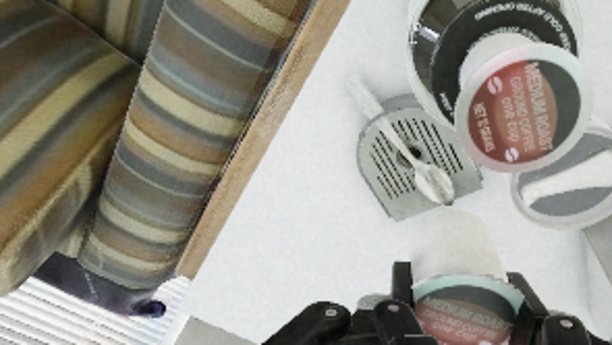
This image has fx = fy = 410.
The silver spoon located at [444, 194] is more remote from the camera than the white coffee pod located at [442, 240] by 23.3cm.
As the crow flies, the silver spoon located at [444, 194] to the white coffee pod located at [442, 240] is 25.0cm.
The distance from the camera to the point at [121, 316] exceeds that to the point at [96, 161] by 41.7cm.
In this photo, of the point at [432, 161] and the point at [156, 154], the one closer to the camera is the point at [432, 161].
